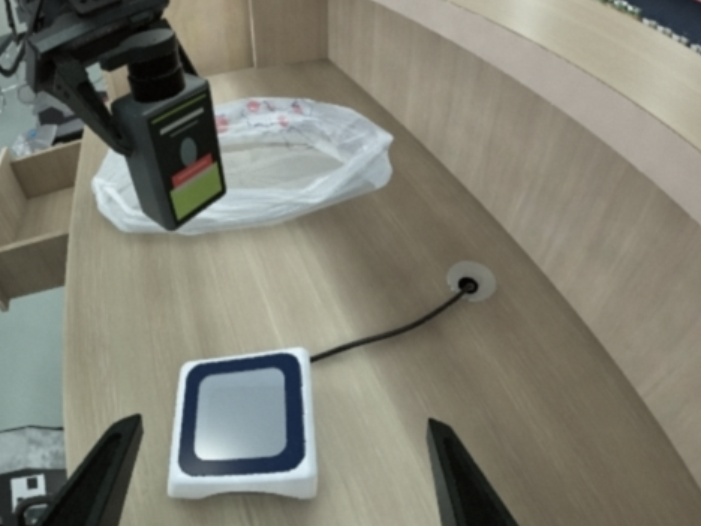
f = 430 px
To line the gripper up with the dark grey bottle at (180,186), it should move seven centimetres left and two centimetres up.
For alignment with point (535,511), the direction of travel is right.
Measured along the approach axis, the fingertips are short of the dark grey bottle at (180,186) by nineteen centimetres.
In this camera frame, the fingers aim at point (535,511) once they move down.
